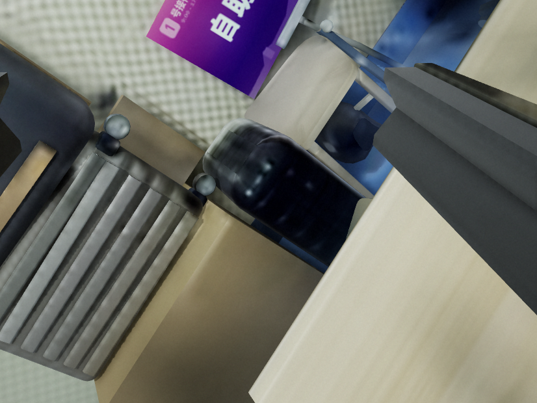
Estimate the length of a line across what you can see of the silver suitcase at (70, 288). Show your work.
Actual size ≈ 55.9 cm
Opposite edges: (23, 358), (153, 167)
Size in the image = √((153 − 23)² + (358 − 167)²) = 231 px
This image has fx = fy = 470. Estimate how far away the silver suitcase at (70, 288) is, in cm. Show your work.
Depth = focal length × actual size ÷ size in the image = 470 × 55.9 ÷ 231 = 113.7 cm
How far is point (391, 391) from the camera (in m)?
0.370
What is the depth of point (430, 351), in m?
0.363
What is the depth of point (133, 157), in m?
1.166
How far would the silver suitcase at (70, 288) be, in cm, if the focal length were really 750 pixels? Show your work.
Depth = focal length × actual size ÷ size in the image = 750 × 55.9 ÷ 231 = 181.5 cm
